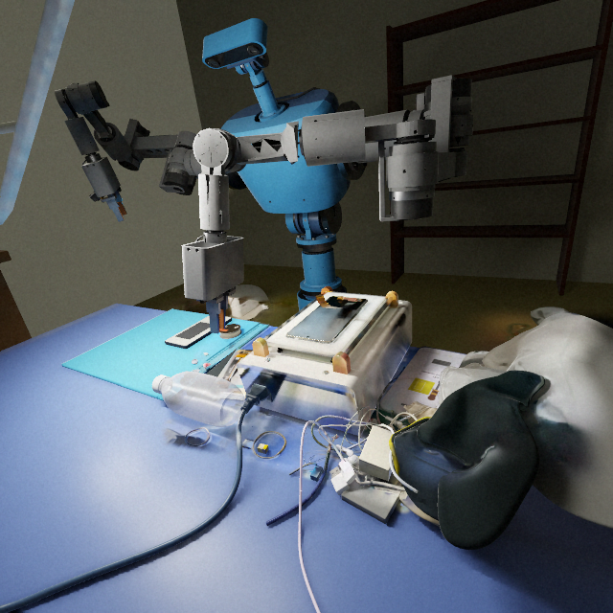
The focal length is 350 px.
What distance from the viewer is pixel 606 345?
40.8cm

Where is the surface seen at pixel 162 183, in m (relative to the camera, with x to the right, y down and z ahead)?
(-0.449, -0.383, 1.097)

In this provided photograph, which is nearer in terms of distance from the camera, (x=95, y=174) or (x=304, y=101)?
(x=304, y=101)

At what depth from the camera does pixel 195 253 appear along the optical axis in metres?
0.530

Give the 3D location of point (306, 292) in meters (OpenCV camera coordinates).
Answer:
(0.001, -0.043, 1.098)

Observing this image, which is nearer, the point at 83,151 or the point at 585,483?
the point at 585,483

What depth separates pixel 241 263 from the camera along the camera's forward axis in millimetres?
650

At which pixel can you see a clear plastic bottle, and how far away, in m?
(201, 407), 0.496 m

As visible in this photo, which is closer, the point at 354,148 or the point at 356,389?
the point at 356,389

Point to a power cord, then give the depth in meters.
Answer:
(261, 391), 0.492 meters

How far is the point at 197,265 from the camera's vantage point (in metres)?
0.536

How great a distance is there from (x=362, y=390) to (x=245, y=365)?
0.548 ft

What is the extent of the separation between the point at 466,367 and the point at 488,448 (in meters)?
0.130

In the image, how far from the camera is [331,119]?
516 millimetres

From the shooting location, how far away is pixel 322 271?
107.1 cm

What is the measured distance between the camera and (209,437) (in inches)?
19.52

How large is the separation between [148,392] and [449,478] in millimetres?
498

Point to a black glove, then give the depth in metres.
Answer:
(507, 442), 0.320 metres

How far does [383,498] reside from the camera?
1.225 feet

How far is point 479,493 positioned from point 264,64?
84.2 centimetres
